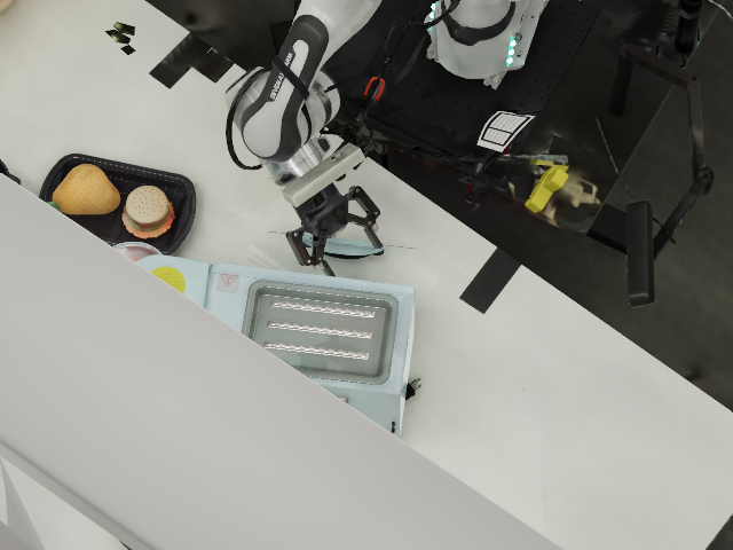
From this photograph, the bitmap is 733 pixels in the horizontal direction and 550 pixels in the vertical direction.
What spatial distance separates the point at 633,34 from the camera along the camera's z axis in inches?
151.63

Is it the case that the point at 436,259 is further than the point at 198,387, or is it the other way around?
the point at 436,259

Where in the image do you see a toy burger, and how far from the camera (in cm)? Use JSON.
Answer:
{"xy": [150, 222], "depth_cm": 358.5}

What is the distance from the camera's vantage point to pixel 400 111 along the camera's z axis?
3.78 meters

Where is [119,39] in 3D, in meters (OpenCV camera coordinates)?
(-0.424, -0.404, 3.792)

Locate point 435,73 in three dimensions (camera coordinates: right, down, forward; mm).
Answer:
(119, -347, 3807)

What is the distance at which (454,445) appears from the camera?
3.47 m

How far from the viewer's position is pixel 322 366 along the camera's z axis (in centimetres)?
332.1

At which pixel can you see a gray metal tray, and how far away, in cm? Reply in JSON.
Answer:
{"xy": [363, 329], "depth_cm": 334.6}

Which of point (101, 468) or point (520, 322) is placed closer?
point (101, 468)

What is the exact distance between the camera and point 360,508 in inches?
63.28

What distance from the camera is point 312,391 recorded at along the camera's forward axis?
1647 mm

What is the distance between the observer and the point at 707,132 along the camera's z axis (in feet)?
15.04

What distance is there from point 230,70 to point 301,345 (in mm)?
640

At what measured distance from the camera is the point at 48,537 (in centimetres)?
341.0

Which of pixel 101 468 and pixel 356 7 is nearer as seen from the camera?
pixel 101 468

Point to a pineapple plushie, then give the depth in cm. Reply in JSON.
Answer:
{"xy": [84, 180], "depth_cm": 357.1}

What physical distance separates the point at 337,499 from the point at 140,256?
1.85 m

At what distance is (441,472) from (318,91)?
1.77 metres

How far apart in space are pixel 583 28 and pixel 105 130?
33.33 inches
